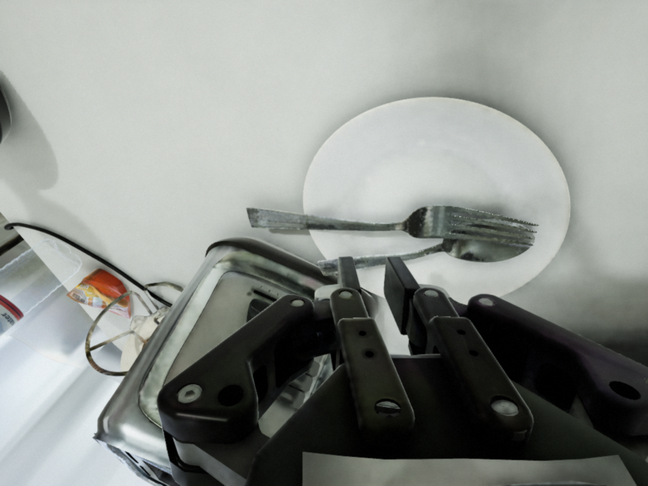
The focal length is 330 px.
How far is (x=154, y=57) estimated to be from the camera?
0.230 metres

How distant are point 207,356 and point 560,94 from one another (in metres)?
0.203

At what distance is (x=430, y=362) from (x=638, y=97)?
0.570 ft

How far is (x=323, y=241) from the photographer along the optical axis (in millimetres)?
269

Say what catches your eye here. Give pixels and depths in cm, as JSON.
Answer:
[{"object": "wire holder", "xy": [90, 332], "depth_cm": 39.4}, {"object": "clear water bottle", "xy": [20, 290], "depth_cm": 41.3}, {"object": "silver fork", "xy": [424, 222], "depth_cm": 23.0}, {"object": "orange bag", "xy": [104, 286], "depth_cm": 47.8}]

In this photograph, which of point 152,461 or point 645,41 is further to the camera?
point 152,461

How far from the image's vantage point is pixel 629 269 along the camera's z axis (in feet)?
0.709

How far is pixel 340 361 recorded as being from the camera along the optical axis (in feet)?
0.328

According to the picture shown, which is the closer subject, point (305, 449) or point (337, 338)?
point (305, 449)

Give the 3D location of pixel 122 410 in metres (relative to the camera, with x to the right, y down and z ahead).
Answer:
(-0.128, 0.106, 0.207)

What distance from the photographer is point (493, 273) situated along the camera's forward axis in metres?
0.239

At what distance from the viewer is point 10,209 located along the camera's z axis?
45.5 centimetres

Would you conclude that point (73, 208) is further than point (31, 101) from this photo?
Yes

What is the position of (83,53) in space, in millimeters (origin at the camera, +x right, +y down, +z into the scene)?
(-183, -144, 248)

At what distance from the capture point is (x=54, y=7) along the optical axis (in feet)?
0.758

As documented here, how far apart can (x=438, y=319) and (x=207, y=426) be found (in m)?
0.070

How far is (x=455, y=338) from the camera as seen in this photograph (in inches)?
3.62

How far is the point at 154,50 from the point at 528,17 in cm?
22.7
